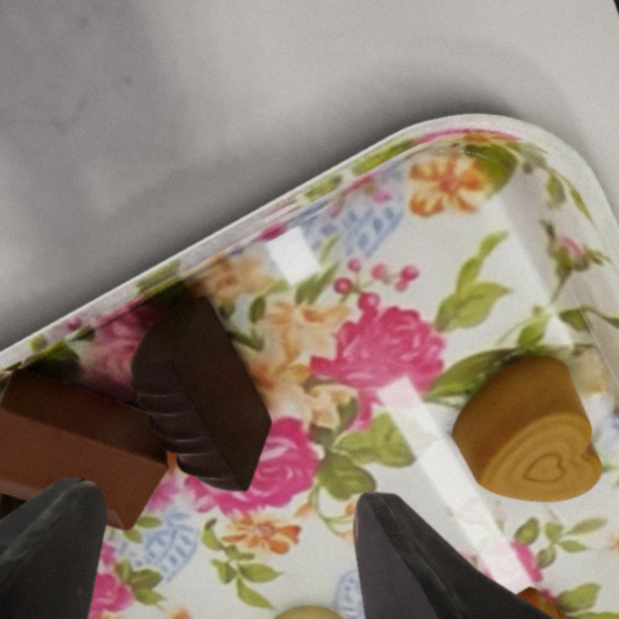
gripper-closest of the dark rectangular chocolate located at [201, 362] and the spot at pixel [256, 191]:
the dark rectangular chocolate located at [201, 362]
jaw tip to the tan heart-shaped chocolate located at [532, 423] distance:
6.6 centimeters
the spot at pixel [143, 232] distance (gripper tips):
5.4 centimeters
